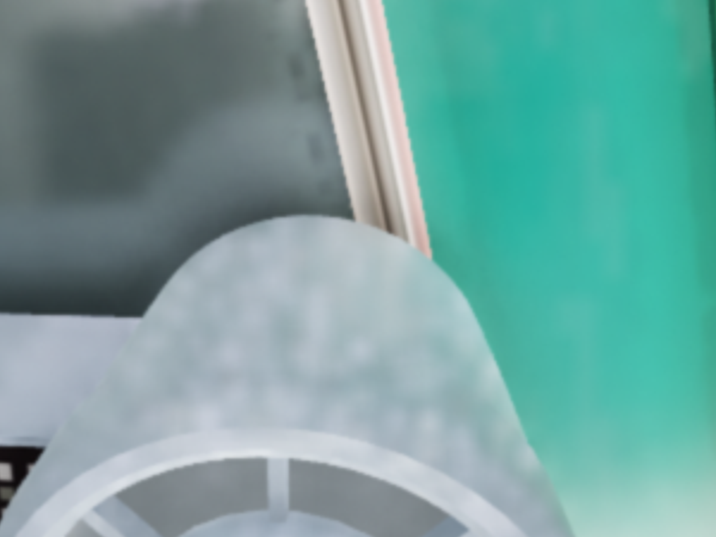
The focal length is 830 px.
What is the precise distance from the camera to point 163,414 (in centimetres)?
6.8

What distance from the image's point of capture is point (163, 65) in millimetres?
114

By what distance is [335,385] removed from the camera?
2.74 inches

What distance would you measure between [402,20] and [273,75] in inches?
0.76

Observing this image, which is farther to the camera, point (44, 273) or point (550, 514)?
point (44, 273)

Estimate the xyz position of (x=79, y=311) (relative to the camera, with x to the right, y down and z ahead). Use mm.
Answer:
(-44, 7, 127)

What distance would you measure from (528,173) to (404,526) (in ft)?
0.18

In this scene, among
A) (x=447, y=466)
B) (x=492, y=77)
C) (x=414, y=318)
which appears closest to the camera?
(x=447, y=466)

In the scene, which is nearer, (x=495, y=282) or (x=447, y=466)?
(x=447, y=466)

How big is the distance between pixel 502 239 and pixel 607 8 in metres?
0.04

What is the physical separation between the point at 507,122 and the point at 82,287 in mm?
68

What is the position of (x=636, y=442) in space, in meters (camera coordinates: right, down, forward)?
(0.045, 0.028, 0.146)

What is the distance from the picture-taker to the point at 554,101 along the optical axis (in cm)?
12.1

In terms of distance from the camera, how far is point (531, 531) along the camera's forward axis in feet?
0.23

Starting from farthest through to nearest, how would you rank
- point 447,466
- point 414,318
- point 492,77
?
1. point 492,77
2. point 414,318
3. point 447,466

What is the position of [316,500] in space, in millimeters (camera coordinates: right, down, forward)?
(-5, 26, 96)

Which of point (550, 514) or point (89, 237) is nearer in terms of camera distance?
point (550, 514)

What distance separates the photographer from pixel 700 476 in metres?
0.15

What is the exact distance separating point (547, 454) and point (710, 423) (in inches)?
1.05

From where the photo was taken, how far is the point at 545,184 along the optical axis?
0.13 meters

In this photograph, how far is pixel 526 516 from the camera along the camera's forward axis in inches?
2.76

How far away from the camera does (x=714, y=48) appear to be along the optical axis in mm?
120

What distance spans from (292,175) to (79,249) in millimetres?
34
